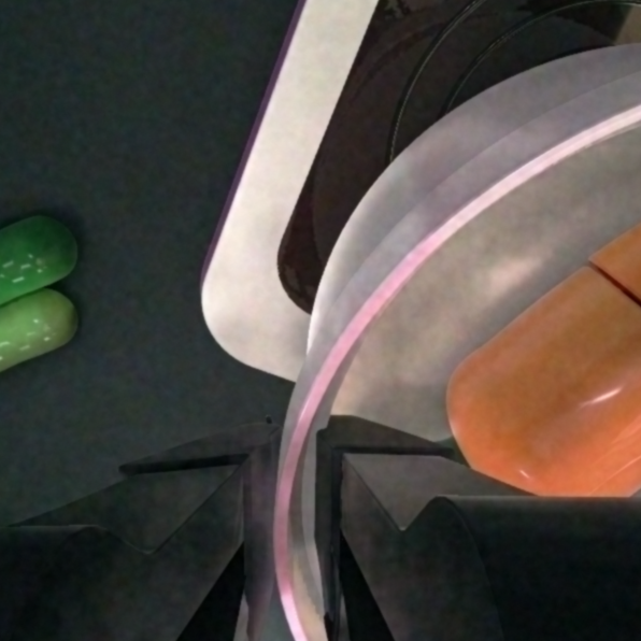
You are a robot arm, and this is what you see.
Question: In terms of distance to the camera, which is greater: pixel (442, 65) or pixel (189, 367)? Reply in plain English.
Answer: The farther one is pixel (189, 367).

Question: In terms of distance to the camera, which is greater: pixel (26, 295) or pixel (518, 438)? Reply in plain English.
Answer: The farther one is pixel (26, 295).

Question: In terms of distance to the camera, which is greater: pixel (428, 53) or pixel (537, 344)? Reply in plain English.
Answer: The farther one is pixel (428, 53).

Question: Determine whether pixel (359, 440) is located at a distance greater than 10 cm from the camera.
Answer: No.

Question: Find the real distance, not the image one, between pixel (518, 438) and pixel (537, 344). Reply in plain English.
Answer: I'd say 1.5 cm.

